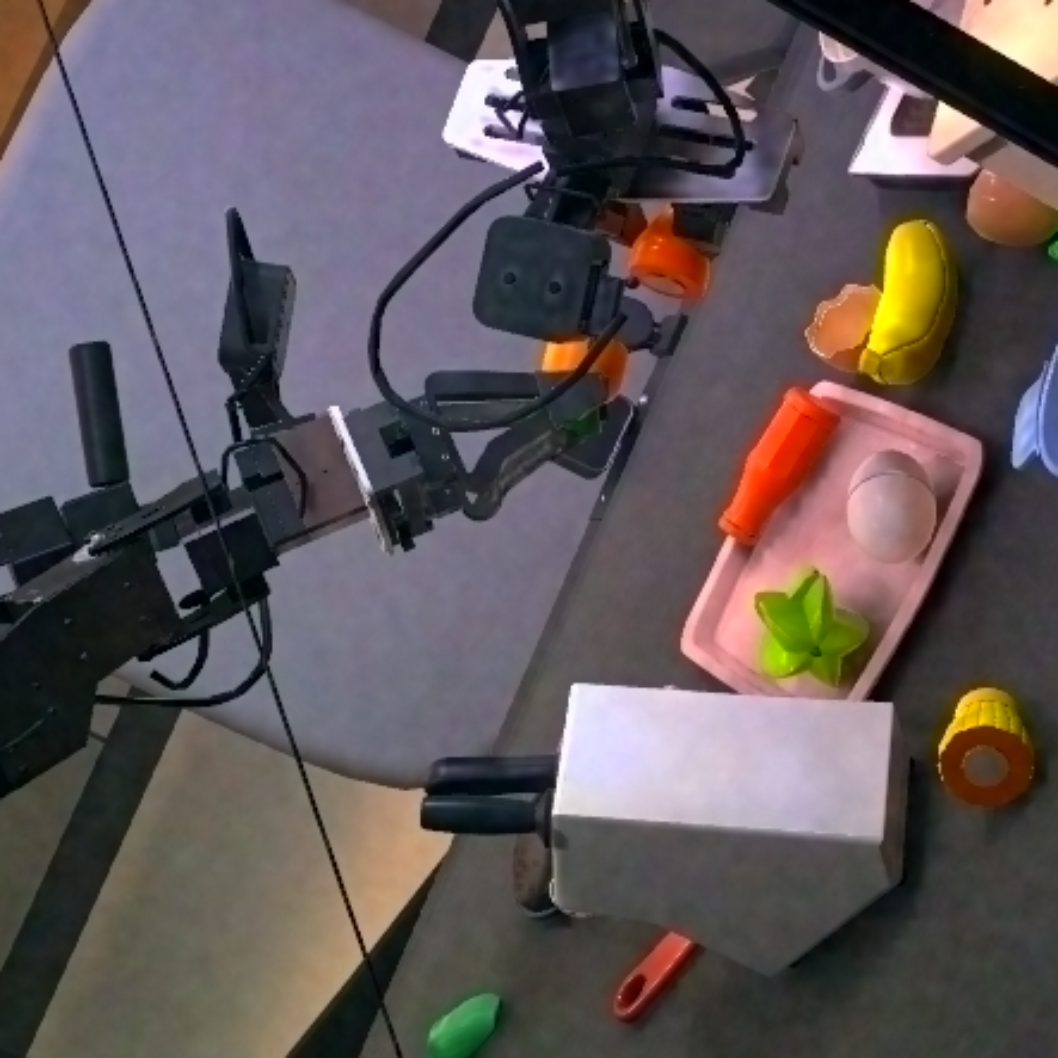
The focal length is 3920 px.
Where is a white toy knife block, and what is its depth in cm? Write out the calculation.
Pixel: (734, 849)
Endpoints: (552, 823), (902, 845)
Size in the image = √((902 - 552)² + (845 - 823)²) = 351 px
Physical size ≈ 14.3 cm
Distance = focal length · physical size / size in the image = 3920 · 14.3 / 351 = 159.7 cm
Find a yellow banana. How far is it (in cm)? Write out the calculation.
Pixel: (903, 335)
Endpoints: (881, 296), (955, 314)
Size in the image = √((955 - 881)² + (314 - 296)²) = 76 px
Physical size ≈ 3.5 cm
Distance = focal length · physical size / size in the image = 3920 · 3.5 / 76 = 180.5 cm
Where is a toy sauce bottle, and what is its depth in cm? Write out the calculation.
Pixel: (770, 466)
Endpoints: (732, 536), (819, 398)
Size in the image = √((819 - 732)² + (536 - 398)²) = 163 px
Physical size ≈ 7.8 cm
Distance = focal length · physical size / size in the image = 3920 · 7.8 / 163 = 187.6 cm
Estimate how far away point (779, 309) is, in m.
2.01
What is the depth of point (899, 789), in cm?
162.1
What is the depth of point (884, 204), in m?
1.96
